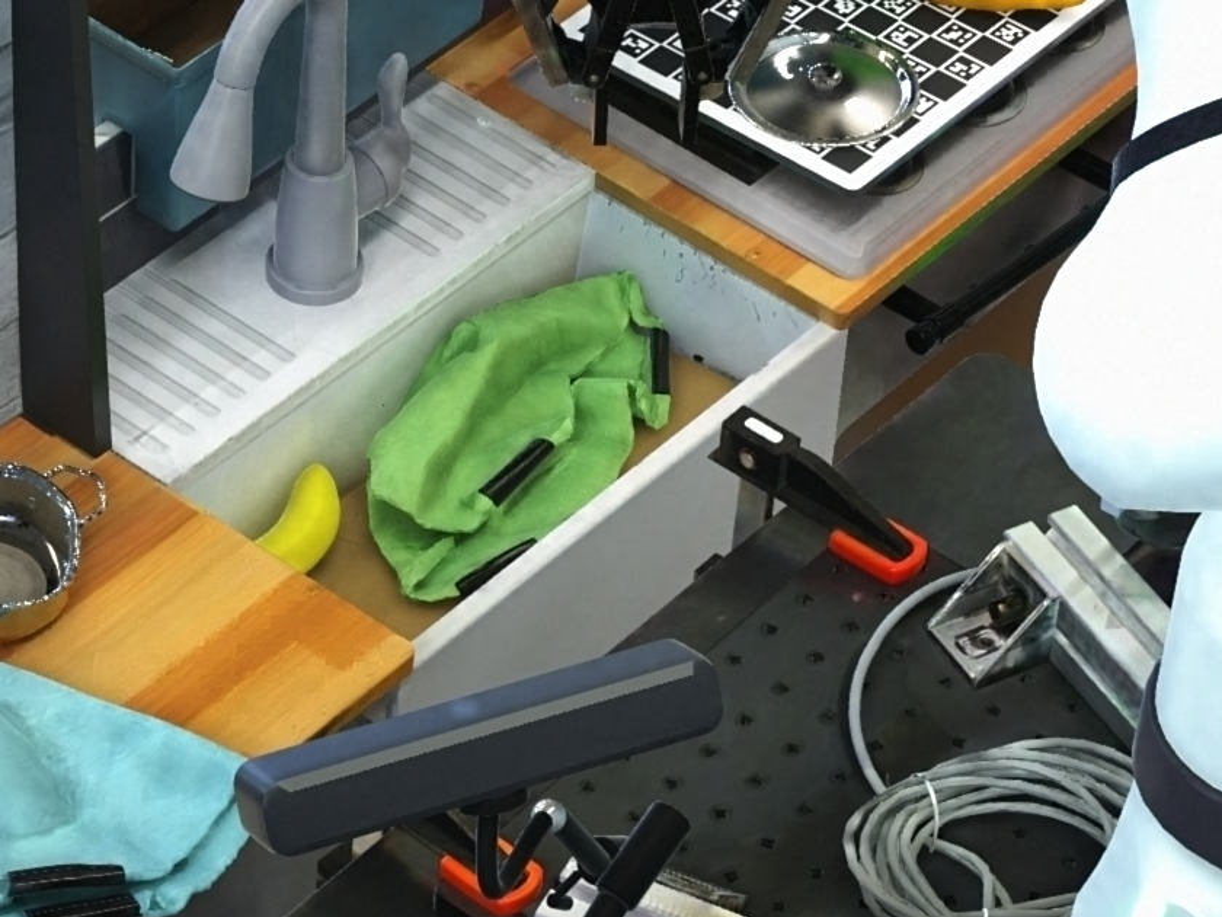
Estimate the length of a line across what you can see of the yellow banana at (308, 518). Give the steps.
True span ≈ 2.8 cm
Edge pixels: (288, 504), (334, 536)
Span in pixels = √((334 - 288)² + (536 - 504)²) = 56 px
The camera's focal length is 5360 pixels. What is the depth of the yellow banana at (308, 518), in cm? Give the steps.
Depth = focal length × true span / span in pixels = 5360 × 2.8 / 56 = 268.0 cm
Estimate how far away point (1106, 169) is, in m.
2.895
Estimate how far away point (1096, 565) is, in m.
2.323
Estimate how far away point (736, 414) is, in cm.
238.4
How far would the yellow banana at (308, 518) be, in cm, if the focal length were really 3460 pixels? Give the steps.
Depth = focal length × true span / span in pixels = 3460 × 2.8 / 56 = 173.0 cm
